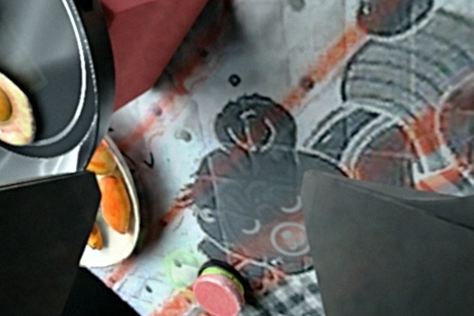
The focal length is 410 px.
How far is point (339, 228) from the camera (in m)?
0.085
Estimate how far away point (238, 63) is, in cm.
25.7
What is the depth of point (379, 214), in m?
0.063
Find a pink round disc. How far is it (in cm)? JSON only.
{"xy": [210, 292], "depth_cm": 33.7}
